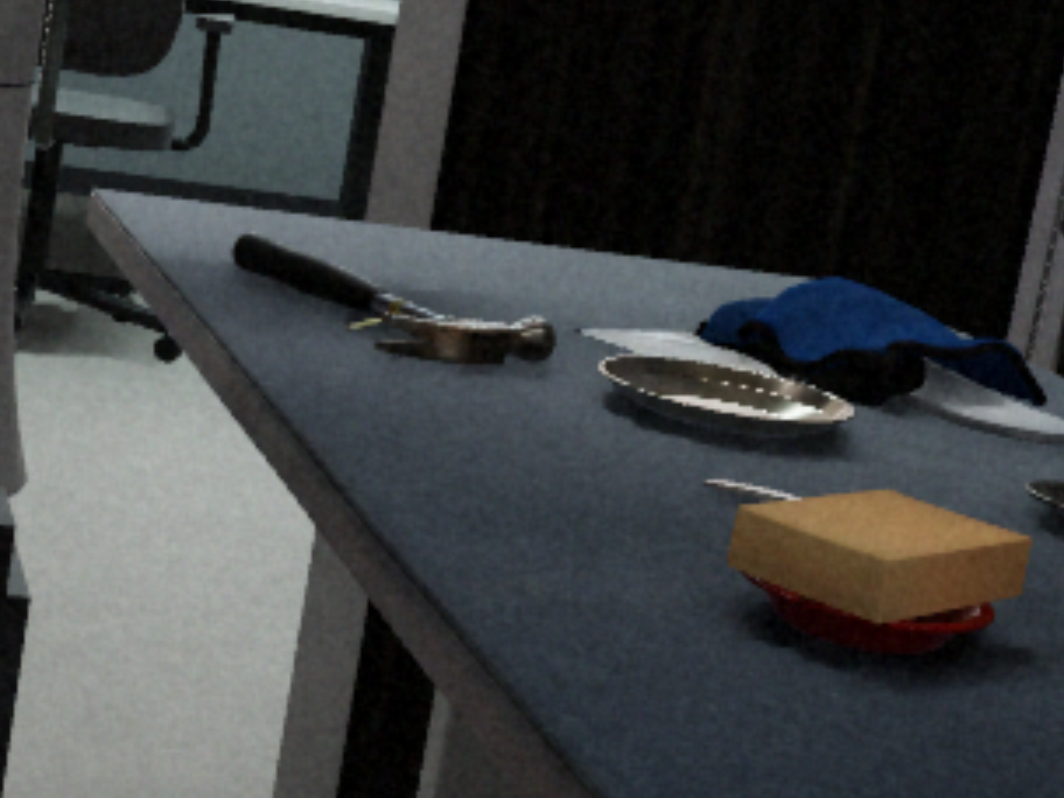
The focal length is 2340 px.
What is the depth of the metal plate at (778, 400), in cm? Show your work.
Physical size: about 12.7 cm
Opposite edges: (602, 374), (843, 422)
Apparent size = sqrt((843 - 602)^2 + (422 - 374)^2) = 246 px
Distance from the camera = focal length * physical size / apparent size = 2340 * 12.7 / 246 = 120.8 cm
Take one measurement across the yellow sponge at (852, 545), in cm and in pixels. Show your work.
Physical size: about 11.2 cm
Opposite edges: (740, 507), (1006, 598)
Apparent size = sqrt((1006 - 740)^2 + (598 - 507)^2) = 281 px
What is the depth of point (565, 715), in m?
0.734
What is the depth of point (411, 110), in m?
2.269
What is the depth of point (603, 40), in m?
2.141
